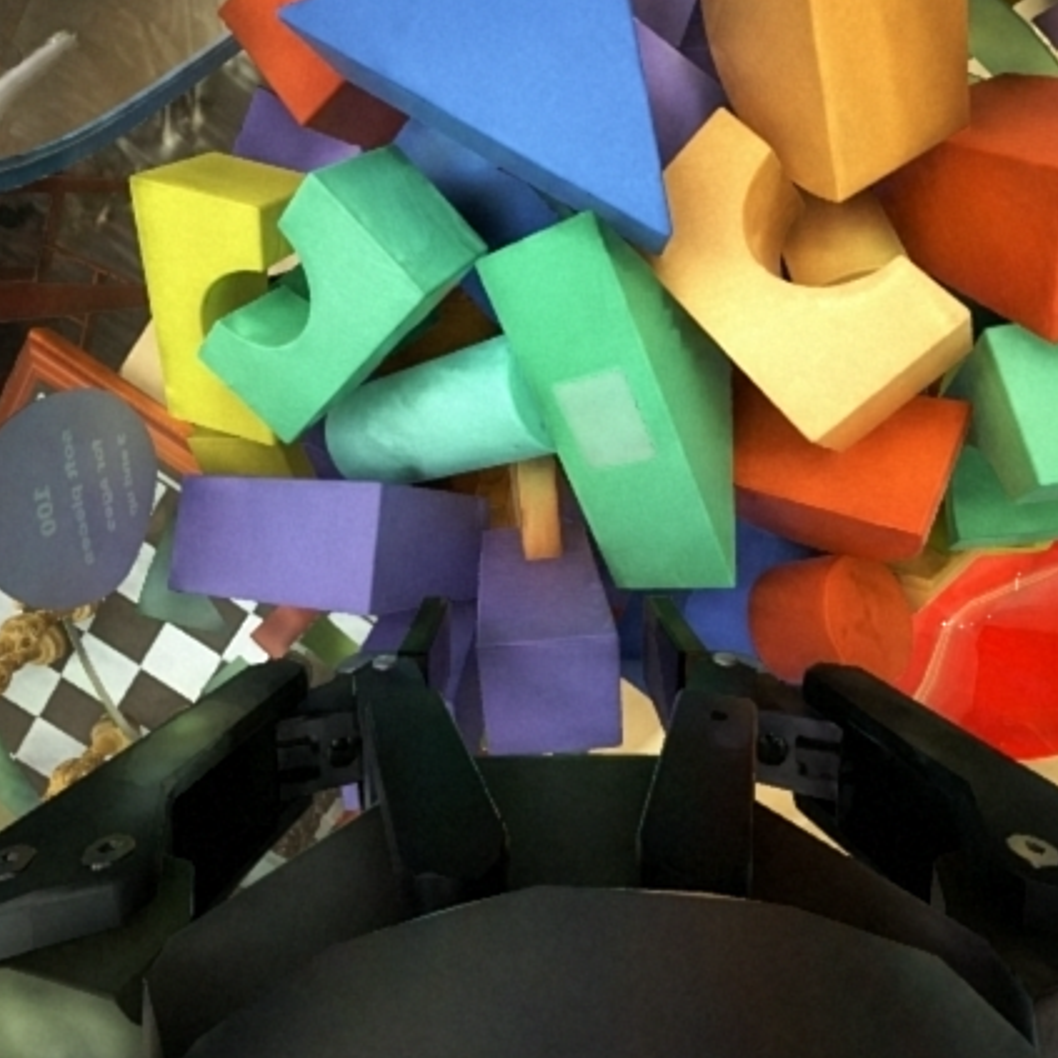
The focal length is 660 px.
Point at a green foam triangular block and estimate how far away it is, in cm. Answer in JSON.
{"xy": [586, 341], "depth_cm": 16.1}
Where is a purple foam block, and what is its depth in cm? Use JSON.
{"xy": [549, 639], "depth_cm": 17.2}
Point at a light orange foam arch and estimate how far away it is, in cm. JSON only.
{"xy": [721, 271], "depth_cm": 15.3}
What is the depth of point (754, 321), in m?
0.148
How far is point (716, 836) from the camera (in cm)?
7.0
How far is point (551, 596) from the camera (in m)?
0.192
